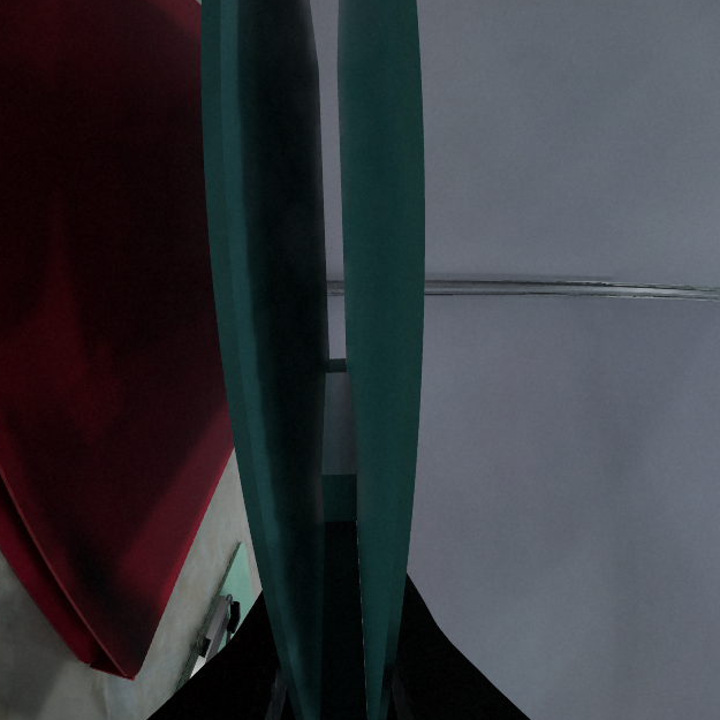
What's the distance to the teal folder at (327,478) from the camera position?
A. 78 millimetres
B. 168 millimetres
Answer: B.
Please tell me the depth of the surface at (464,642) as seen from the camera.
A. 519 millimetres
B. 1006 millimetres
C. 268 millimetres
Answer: A.
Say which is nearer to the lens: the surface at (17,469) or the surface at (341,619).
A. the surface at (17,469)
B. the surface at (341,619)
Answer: A.
